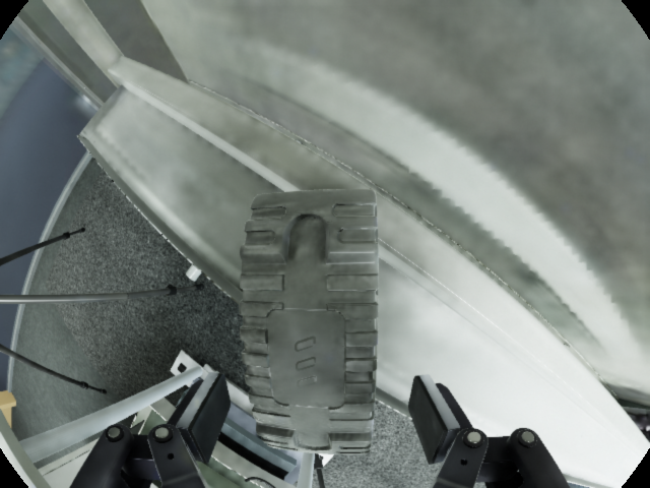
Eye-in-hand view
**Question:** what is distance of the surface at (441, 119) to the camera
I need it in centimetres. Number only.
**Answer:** 38.1

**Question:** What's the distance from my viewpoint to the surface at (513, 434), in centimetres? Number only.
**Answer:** 5.5

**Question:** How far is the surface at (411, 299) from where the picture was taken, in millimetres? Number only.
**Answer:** 162

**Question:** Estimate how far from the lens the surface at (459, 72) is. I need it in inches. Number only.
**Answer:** 10.9

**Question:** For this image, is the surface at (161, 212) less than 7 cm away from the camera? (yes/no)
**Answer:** no

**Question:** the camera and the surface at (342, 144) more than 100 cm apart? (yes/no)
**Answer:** no

